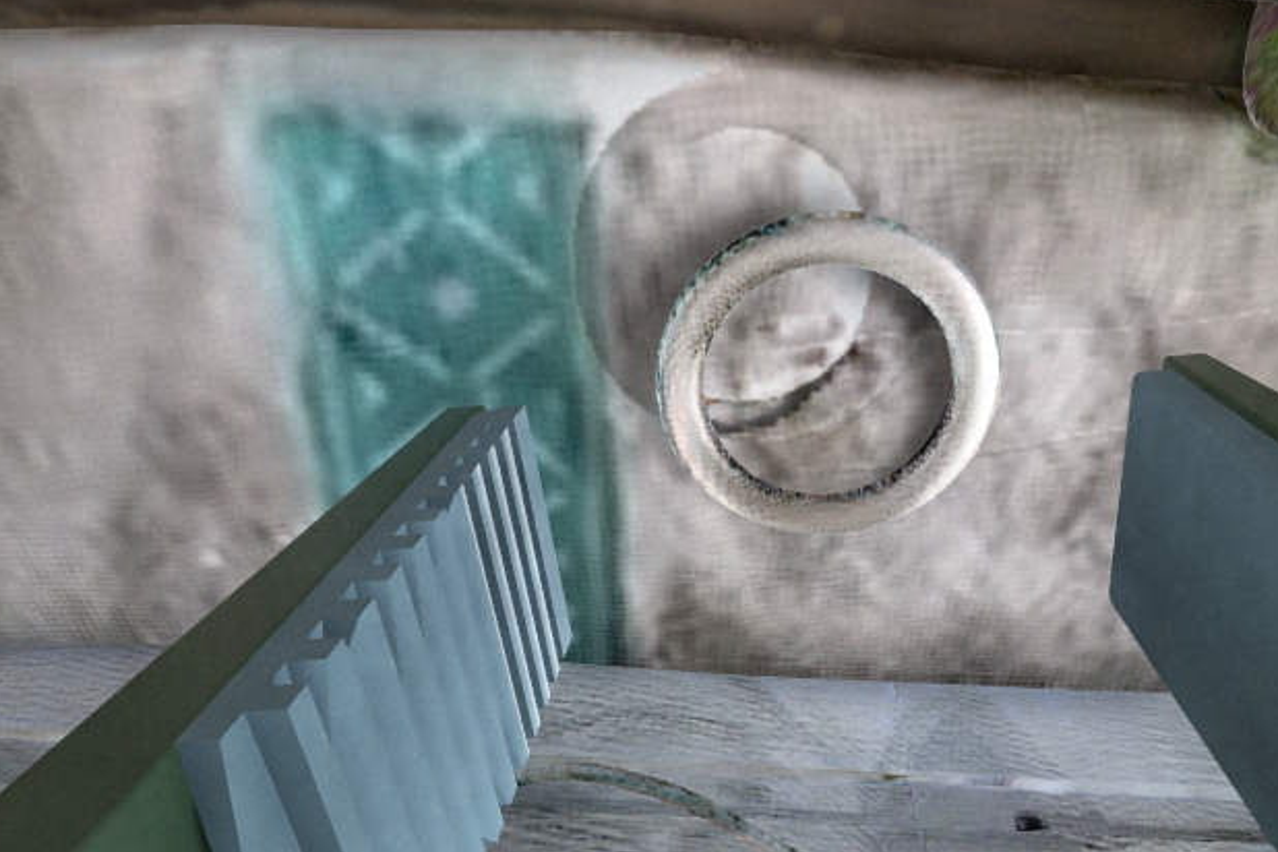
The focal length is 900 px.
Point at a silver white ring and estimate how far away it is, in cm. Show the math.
Location: (958, 433)
Opposite edges: (656, 372), (1000, 372)
Size in pixels = 1000 − 656 = 344 px
Physical size ≈ 3.8 cm
Distance from the camera = focal length × physical size ÷ size in pixels = 900 × 3.8 ÷ 344 = 9.9 cm
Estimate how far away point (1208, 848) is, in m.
0.110
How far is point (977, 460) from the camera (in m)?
0.109
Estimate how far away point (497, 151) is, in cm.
9.3
